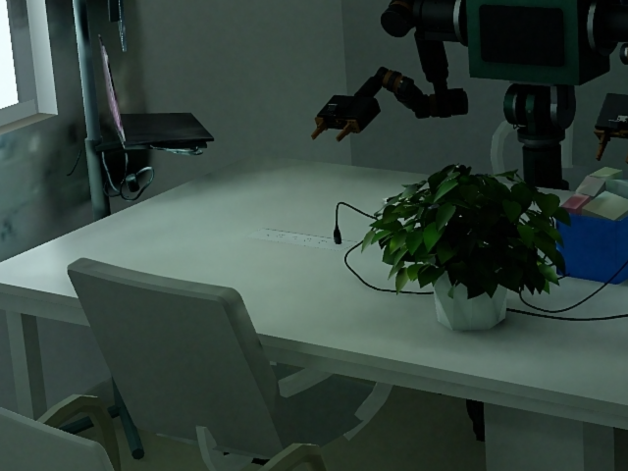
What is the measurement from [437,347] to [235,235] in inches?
37.52

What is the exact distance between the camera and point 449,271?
147.70 inches

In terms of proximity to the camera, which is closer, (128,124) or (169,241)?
(169,241)

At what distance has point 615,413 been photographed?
347.1cm

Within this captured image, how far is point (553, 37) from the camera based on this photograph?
471.2 centimetres

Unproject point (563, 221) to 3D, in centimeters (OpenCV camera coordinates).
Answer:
(50.0, -2.8, 377.9)

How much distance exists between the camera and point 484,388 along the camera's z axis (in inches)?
143.04

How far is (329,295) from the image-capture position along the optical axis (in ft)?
13.563

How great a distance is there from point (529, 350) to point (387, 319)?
35.9 cm

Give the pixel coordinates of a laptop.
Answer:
[136,124]

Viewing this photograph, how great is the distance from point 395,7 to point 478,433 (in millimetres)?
1166

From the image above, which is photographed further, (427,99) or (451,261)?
(427,99)

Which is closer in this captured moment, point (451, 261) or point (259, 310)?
point (451, 261)

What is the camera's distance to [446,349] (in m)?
3.777

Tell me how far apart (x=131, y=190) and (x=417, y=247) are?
1.331 m

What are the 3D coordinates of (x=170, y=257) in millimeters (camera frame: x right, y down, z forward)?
(-341, 52, 4471)

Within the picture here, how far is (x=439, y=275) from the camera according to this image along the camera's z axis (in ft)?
12.382

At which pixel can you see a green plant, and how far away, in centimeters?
(479,301), 383.8 centimeters

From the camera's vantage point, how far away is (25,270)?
14.615 feet
